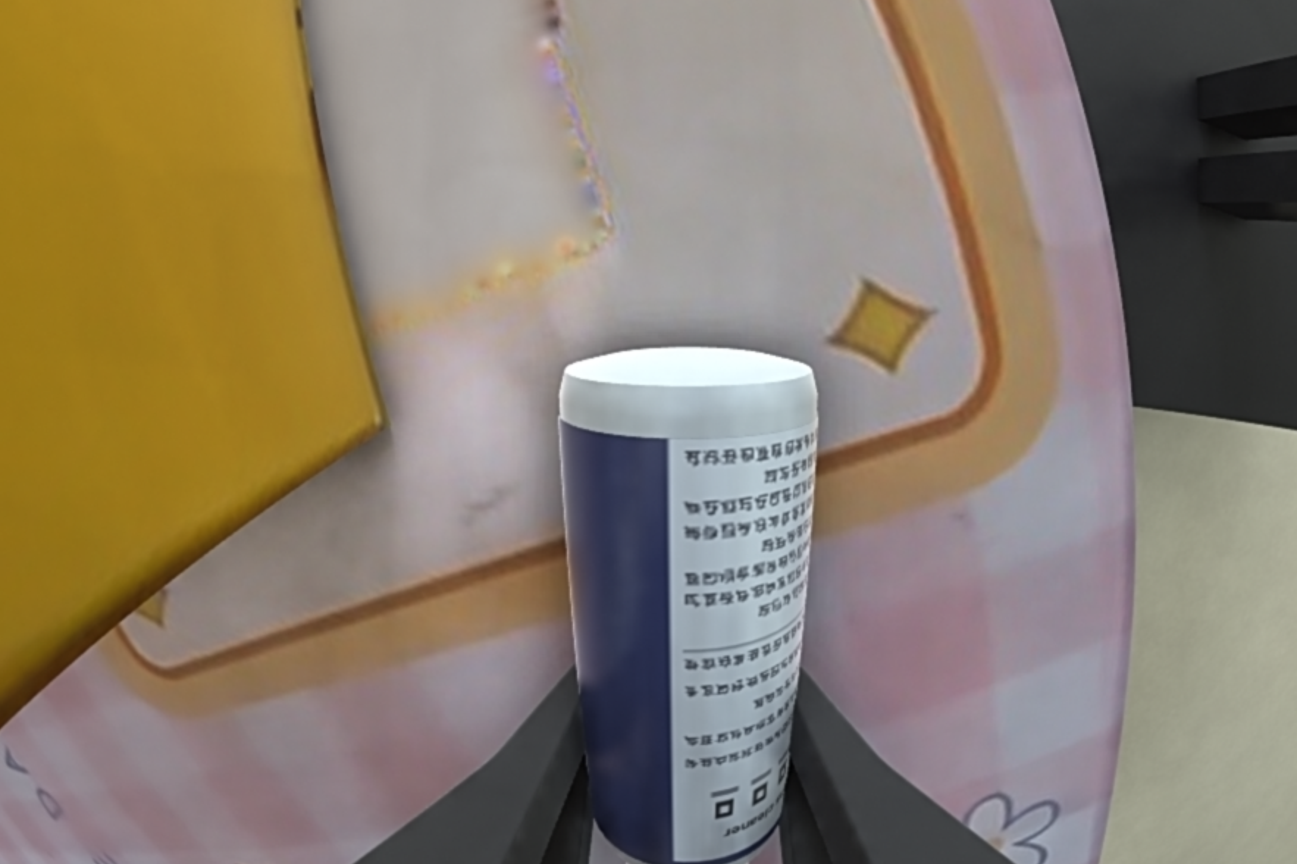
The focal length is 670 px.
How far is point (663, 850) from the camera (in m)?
0.089
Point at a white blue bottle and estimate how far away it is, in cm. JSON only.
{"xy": [689, 628], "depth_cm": 7.5}
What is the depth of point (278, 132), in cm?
7.0
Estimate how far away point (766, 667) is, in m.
0.081
